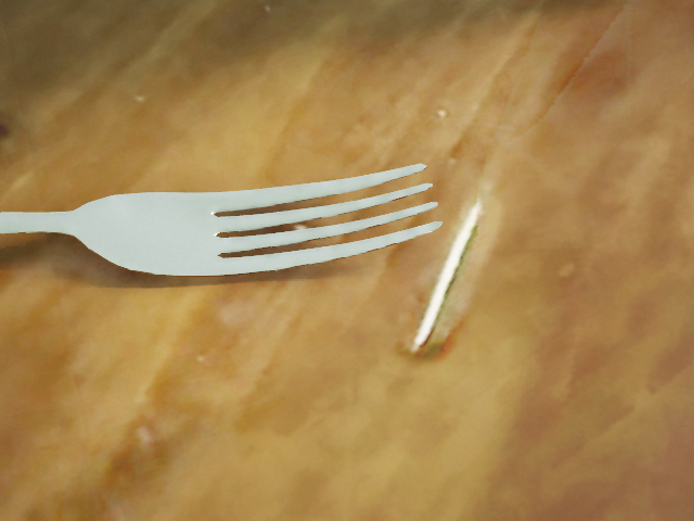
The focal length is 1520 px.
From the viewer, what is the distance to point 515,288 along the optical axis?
330 mm

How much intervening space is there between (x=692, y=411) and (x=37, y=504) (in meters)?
0.131

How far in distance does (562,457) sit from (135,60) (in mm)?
153

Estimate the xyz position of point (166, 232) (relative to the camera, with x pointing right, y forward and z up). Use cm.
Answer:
(-4.0, 33.4, 0.6)

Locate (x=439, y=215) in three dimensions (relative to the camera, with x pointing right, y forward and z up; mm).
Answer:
(21, 345, 10)

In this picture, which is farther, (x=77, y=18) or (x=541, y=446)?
(x=77, y=18)

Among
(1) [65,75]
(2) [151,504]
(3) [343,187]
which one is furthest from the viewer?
(1) [65,75]

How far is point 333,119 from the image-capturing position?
1.204 ft

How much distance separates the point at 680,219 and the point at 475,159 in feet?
0.162

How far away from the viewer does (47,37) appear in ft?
1.262

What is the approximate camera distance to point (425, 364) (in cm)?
31.4

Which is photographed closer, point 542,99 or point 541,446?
point 541,446

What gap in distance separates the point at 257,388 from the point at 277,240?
0.132 ft

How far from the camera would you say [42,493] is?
0.287 metres

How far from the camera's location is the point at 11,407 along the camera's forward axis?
301 mm

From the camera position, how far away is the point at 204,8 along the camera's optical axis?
0.396 meters

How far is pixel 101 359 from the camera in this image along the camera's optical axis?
0.311m
